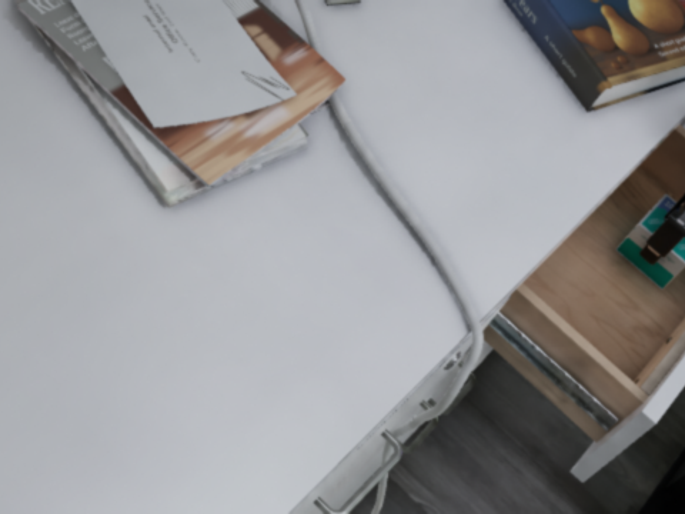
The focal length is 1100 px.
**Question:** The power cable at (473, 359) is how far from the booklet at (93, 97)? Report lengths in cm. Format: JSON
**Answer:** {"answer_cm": 42.0}

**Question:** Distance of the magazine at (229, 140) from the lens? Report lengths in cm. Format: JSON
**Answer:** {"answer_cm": 101.0}

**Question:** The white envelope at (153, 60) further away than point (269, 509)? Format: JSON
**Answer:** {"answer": true}

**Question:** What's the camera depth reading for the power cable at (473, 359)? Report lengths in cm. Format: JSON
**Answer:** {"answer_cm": 99.7}

